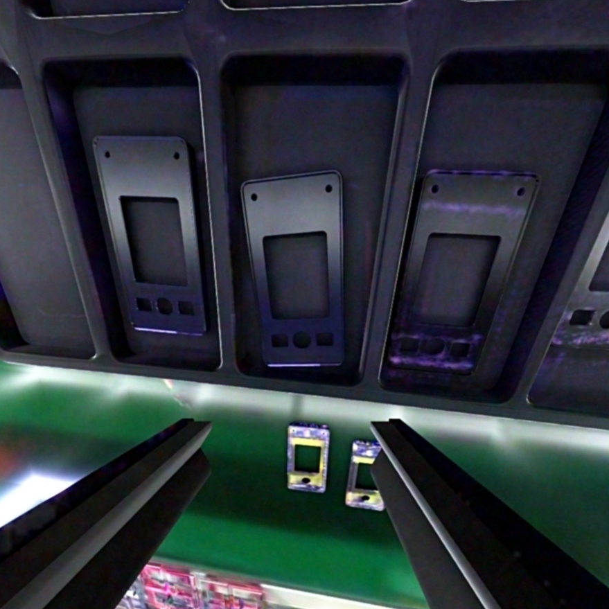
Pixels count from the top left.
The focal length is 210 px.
**Test item: indicate whether point (542, 260) is located left or right of the gripper.**
Right.

**How far is point (490, 313) displaced sideways from the gripper fingers? Roughly is fine.**
Right: 4 inches.

**Approach-axis distance from fingertips to point (490, 313), please. Roughly is fine.**
1 inch.

**How far above or below the gripper's pointing line is point (322, 136) in the wrist camera image? Roughly is fine.**
Up: 6 inches.

